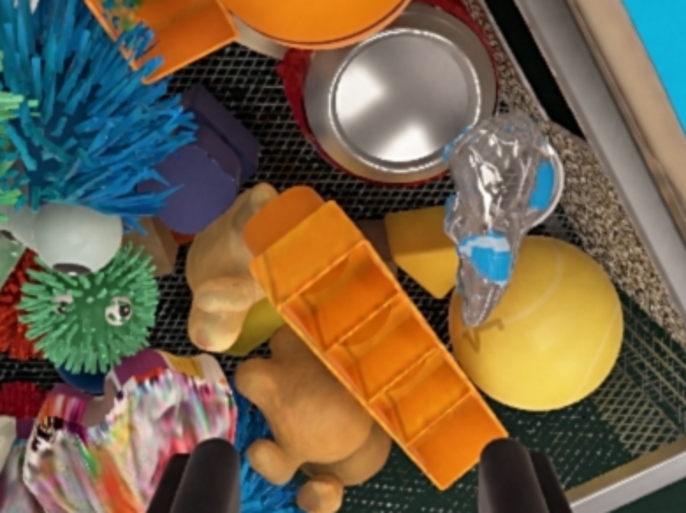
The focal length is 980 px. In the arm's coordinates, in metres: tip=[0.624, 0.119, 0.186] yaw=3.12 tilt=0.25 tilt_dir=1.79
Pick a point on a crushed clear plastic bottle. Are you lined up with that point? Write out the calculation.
Crushed clear plastic bottle: at (488, 167)
Spot straight below the gripper: (341, 244)
Gap right in the picture ~ 0.040 m
Gap up in the picture ~ 0.020 m
Picture right, in the arm's axes = (cos(yaw), sin(yaw)) = (cos(3.12), sin(3.12)) = (-1.000, 0.022)
Picture up, in the arm's axes = (-sin(yaw), cos(yaw)) = (-0.022, -1.000)
Move = gap right * picture right + gap up * picture up = 0.040 * (-1.000, 0.022) + 0.020 * (-0.022, -1.000) = (-0.040, -0.019) m
Goal = tip + move = (0.624, 0.119) + (-0.040, -0.019) = (0.584, 0.100) m
Length of the move = sqrt((-0.040)**2 + (-0.019)**2) = 0.044 m
Lined up (within 0.02 m)? 0.044 >= 0.02, so no
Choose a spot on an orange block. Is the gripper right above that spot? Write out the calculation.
Orange block: at (417, 375)
Spot straight below the gripper: (341, 244)
Gap right in the picture ~ 0.028 m
Gap up in the picture ~ -0.076 m
Picture right, in the arm's axes = (cos(yaw), sin(yaw)) = (cos(3.12), sin(3.12)) = (-1.000, 0.022)
Picture up, in the arm's axes = (-sin(yaw), cos(yaw)) = (-0.022, -1.000)
Move = gap right * picture right + gap up * picture up = 0.028 * (-1.000, 0.022) + (-0.076) * (-0.022, -1.000) = (-0.026, 0.077) m
Goal = tip + move = (0.624, 0.119) + (-0.026, 0.077) = (0.598, 0.196) m
Length of the move = sqrt((-0.026)**2 + 0.077**2) = 0.081 m
Lined up (within 0.02 m)? 0.081 >= 0.02, so no
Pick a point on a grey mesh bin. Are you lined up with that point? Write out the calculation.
Grey mesh bin: at (579, 86)
Spot straight below the gripper: (341, 244)
Gap right in the picture ~ 0.063 m
Gap up in the picture ~ 0.042 m
Picture right, in the arm's axes = (cos(yaw), sin(yaw)) = (cos(3.12), sin(3.12)) = (-1.000, 0.022)
Picture up, in the arm's axes = (-sin(yaw), cos(yaw)) = (-0.022, -1.000)
Move = gap right * picture right + gap up * picture up = 0.063 * (-1.000, 0.022) + 0.042 * (-0.022, -1.000) = (-0.064, -0.041) m
Goal = tip + move = (0.624, 0.119) + (-0.064, -0.041) = (0.560, 0.078) m
Length of the move = sqrt((-0.064)**2 + (-0.041)**2) = 0.076 m
Lined up (within 0.02 m)? 0.076 >= 0.02, so no
